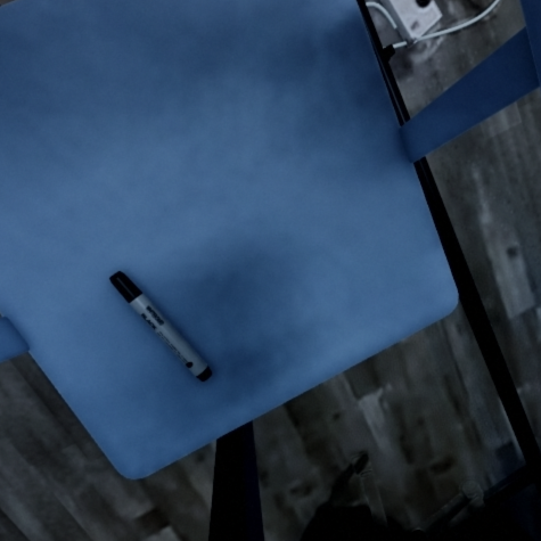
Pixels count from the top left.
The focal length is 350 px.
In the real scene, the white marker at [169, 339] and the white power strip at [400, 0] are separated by 89.5 cm, point to point.
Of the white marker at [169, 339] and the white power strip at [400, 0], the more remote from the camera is the white power strip.
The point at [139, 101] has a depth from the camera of 35.7 cm.
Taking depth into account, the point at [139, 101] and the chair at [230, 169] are 9.9 cm apart.
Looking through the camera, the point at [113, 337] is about 37.3 cm away.
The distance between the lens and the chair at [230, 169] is 36.9 cm.
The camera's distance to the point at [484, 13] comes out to 86.1 cm.
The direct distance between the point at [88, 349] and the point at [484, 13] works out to 110.0 cm.
